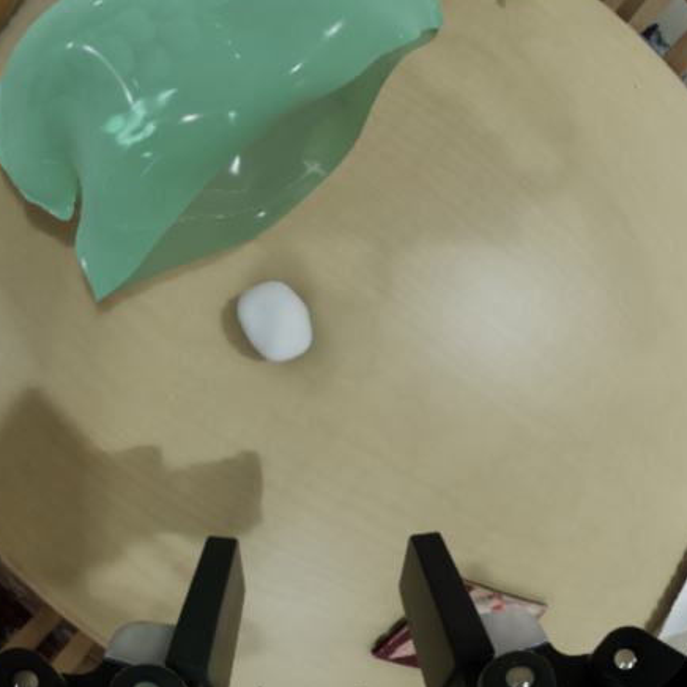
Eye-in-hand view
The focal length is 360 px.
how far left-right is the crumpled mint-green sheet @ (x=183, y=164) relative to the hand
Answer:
Left by 1.4in
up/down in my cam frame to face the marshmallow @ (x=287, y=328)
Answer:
Up
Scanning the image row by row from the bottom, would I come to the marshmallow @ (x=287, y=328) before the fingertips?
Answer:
No
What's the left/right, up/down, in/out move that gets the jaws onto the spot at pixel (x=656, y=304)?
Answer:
Right by 9.0in, up by 2.3in, forward by 3.5in
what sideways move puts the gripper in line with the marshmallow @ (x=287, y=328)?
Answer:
Left by 0.4in
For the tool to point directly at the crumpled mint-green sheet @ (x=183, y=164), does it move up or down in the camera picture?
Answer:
Up
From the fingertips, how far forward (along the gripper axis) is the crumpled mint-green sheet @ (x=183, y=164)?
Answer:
0.9in
